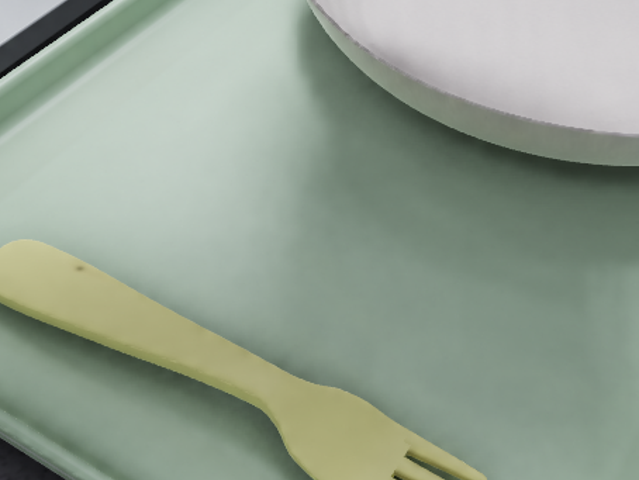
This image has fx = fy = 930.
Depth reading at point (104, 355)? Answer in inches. 10.0 inches
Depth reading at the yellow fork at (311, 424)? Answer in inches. 8.9 inches
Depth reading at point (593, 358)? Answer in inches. 9.9 inches
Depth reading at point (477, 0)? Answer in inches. 14.3 inches
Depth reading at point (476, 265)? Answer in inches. 10.9 inches
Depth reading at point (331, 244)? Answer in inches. 11.1 inches
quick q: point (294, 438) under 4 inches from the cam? no
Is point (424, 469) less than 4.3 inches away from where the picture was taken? no
